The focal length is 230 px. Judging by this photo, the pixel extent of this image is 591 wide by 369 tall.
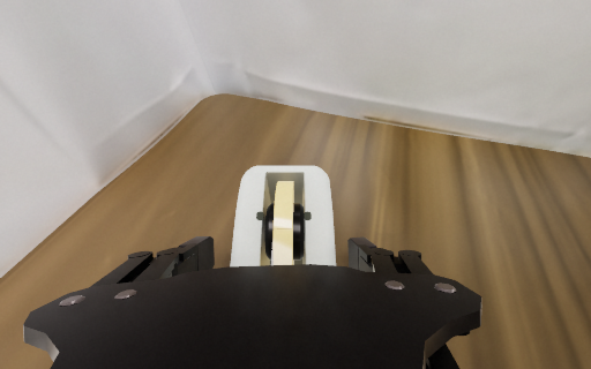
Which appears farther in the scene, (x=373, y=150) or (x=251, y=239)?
(x=373, y=150)

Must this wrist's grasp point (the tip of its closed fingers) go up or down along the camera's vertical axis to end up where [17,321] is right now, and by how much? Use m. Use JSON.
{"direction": "down", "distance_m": 0.043}

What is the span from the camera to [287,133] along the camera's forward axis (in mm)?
239

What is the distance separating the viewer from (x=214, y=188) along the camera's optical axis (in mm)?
191

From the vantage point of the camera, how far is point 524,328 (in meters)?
0.126

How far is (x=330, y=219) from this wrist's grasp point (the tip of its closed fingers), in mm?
31

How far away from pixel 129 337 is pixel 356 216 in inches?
6.11

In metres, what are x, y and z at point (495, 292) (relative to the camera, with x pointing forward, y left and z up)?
(0.138, -0.123, -0.066)

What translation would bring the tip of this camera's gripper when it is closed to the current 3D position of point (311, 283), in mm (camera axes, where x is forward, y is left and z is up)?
(-65, -11, 12)

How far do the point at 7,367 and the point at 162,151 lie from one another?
0.165 meters

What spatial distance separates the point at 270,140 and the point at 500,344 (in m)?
0.219

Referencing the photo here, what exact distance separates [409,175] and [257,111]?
0.584 feet

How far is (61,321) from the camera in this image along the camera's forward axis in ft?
0.135

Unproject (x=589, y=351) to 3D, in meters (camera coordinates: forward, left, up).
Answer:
(0.119, -0.156, -0.088)

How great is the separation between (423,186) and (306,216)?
12.9 centimetres

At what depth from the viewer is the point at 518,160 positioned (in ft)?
0.693

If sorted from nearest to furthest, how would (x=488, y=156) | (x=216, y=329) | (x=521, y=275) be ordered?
(x=216, y=329)
(x=521, y=275)
(x=488, y=156)

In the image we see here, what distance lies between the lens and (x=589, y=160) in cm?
21.1

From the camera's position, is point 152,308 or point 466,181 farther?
point 466,181

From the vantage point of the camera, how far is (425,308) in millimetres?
41

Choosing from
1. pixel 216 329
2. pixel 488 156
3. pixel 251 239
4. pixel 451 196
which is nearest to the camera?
pixel 216 329

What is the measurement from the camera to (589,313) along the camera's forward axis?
13.1 centimetres

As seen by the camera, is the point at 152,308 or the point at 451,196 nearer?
the point at 152,308

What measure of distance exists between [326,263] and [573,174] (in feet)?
0.833

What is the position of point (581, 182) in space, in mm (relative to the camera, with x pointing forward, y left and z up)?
(194, -246, 1)

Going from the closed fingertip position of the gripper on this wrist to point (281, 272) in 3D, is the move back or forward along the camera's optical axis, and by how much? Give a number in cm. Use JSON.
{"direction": "back", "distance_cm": 5.8}

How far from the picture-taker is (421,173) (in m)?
0.201
